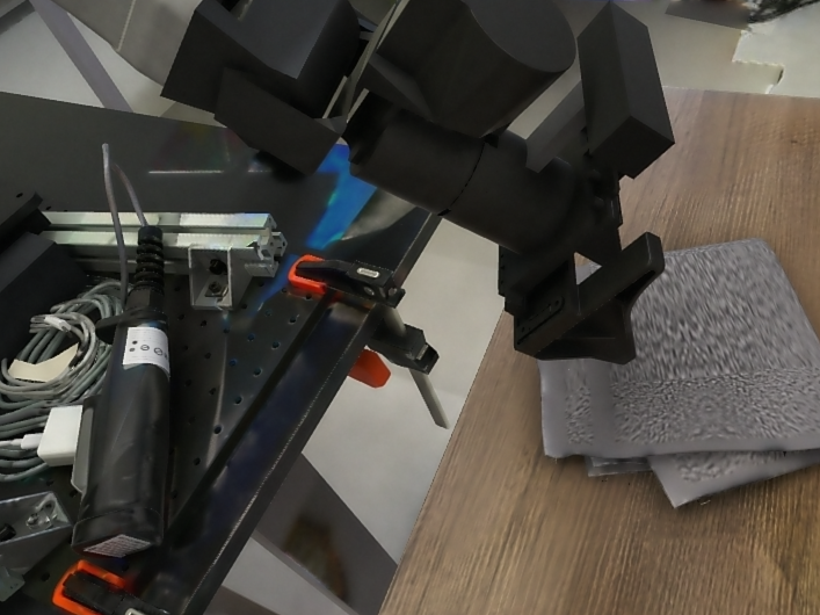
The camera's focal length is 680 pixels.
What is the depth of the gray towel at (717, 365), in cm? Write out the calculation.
Actual size ≈ 19.7 cm
Opposite edges: (541, 427), (815, 332)
Size in pixels = √((815 − 541)² + (427 − 332)²) = 290 px
Depth = focal length × actual size / size in pixels = 680 × 19.7 / 290 = 46.2 cm
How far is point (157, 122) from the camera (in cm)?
80.3
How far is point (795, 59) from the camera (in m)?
1.814
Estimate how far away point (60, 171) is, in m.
0.772
